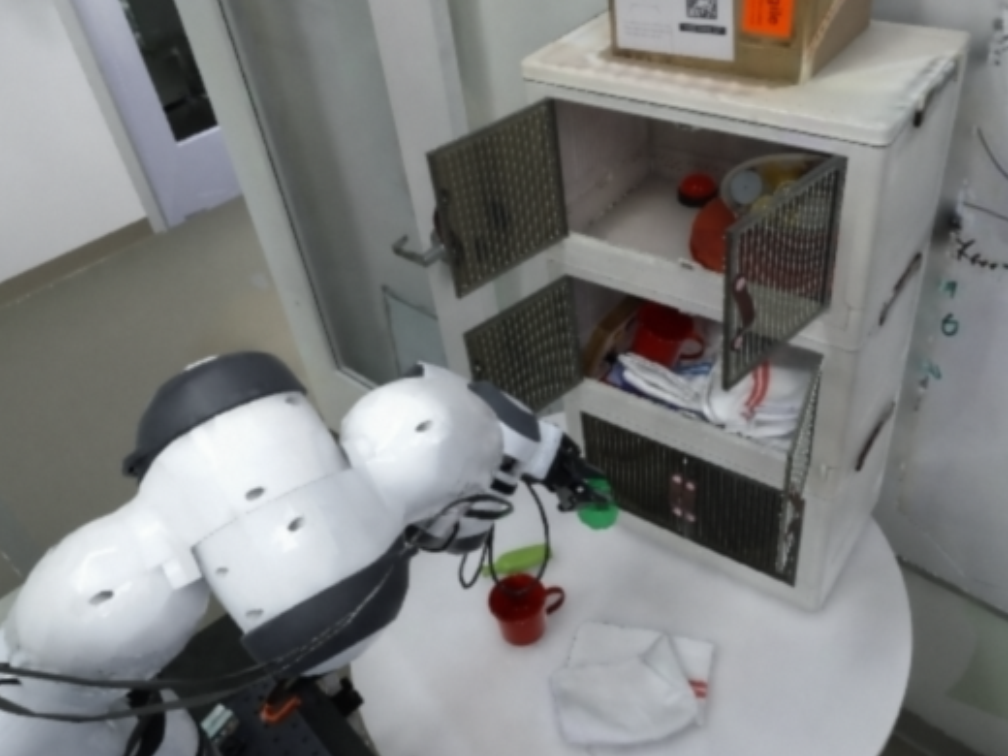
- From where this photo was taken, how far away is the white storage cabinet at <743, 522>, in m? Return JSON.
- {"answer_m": 1.38}
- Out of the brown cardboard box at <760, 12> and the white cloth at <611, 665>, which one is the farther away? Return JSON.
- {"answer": "white cloth"}
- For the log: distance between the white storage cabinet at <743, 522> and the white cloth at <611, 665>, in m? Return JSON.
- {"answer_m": 0.30}
